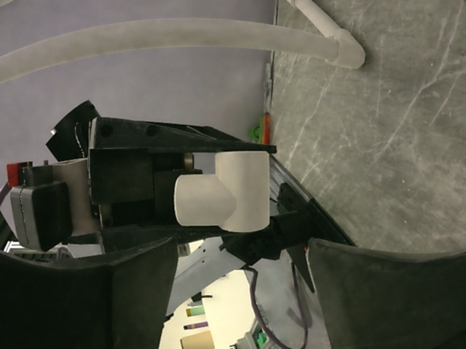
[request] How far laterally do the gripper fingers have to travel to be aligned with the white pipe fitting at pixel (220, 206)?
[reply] 1.2 centimetres to the left.
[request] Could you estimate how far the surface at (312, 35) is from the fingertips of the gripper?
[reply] Roughly 19.3 centimetres.
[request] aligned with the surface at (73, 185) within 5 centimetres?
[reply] No.
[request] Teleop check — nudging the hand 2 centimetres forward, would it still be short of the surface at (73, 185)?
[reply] Yes.
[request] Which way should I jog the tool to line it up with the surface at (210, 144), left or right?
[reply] Left.
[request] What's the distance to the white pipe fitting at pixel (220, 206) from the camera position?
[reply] Roughly 12.3 centimetres.
